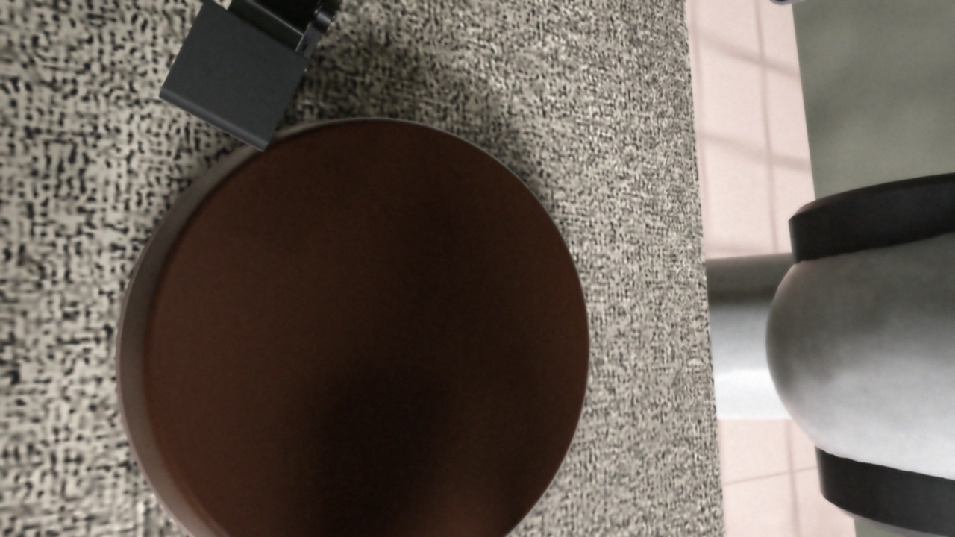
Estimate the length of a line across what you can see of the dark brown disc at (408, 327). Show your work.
True size ≈ 14.7 cm
Opposite edges: (117, 327), (589, 327)
Size in pixels = 589 - 117 = 472 px
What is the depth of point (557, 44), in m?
0.243
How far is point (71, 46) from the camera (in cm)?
15.3
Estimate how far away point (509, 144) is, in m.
0.224
